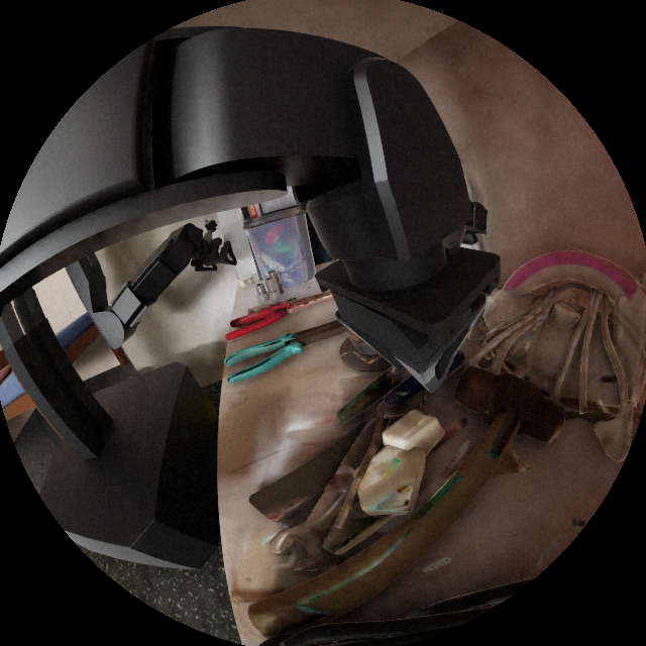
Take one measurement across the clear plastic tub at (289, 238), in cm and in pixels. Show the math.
Actual span ≈ 14.2 cm
Opposite edges: (256, 259), (310, 243)
Span in pixels = √((310 - 256)² + (259 - 243)²) = 56 px
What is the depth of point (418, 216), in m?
0.07
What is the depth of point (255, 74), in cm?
3.6
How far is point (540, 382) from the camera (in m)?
0.13
